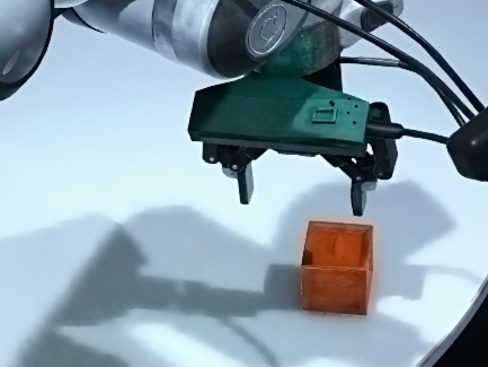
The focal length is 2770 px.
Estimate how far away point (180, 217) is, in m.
2.377
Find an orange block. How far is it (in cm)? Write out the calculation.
Position in the image: (346, 285)
Edges: (333, 312), (340, 222)
Apparent span = sqrt((340 - 333)^2 + (312 - 222)^2) = 90 px
True span: about 7.4 cm
Distance from the camera = focal length * true span / apparent span = 2770 * 7.4 / 90 = 227.8 cm
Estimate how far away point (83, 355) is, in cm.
226.8
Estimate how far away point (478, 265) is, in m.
2.305
